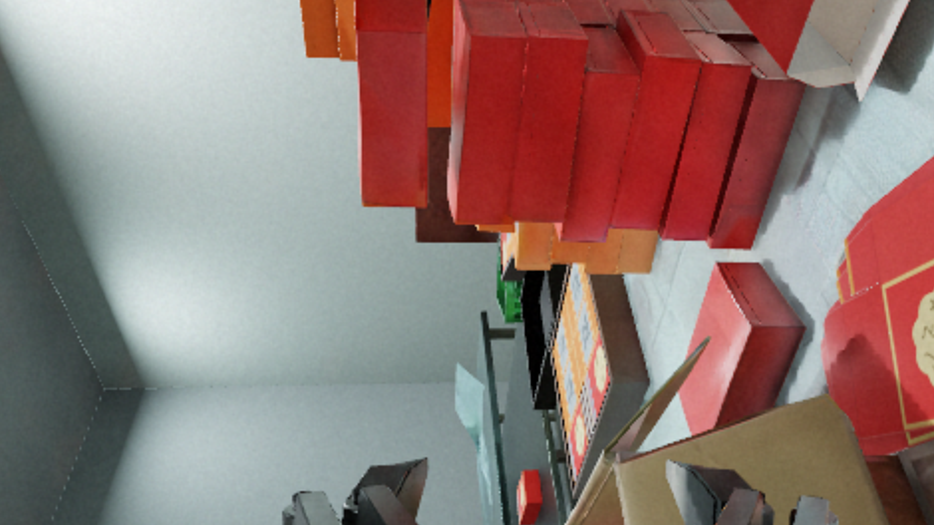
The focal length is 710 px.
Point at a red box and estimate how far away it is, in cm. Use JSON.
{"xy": [382, 179], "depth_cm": 56.2}
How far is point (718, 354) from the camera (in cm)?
61.7
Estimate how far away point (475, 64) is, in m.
0.532
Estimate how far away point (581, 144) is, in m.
0.581
